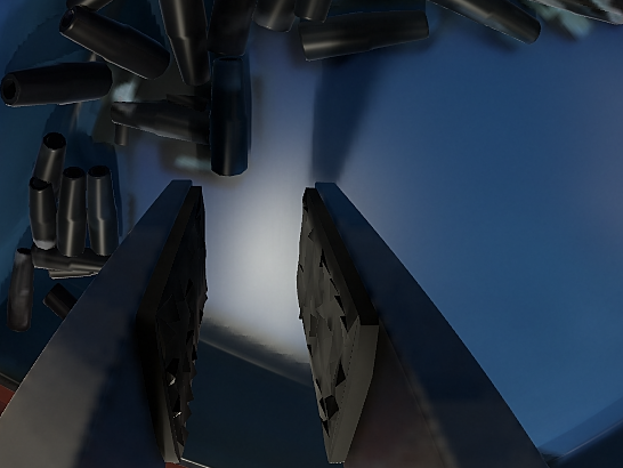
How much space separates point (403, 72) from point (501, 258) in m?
0.058

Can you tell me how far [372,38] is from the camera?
70 mm

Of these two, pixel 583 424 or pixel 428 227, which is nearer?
pixel 428 227

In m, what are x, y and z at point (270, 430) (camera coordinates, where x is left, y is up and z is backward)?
(0.013, -0.066, -0.126)

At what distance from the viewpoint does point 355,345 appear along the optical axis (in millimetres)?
40

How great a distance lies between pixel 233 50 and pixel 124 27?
0.021 metres

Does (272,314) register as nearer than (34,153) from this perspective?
No

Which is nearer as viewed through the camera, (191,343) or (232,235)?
(191,343)

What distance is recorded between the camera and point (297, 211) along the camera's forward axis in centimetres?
9.9

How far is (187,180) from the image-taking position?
0.242 feet

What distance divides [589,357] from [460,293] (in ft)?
0.253

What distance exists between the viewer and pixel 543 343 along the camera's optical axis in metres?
0.127

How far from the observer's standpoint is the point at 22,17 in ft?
0.153

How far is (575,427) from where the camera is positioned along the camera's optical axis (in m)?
0.168

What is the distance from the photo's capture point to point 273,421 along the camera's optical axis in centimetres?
12.9

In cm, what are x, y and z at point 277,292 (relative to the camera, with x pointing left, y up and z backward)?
(0.9, -1.7, -11.4)

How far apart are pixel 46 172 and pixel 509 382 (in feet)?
0.547
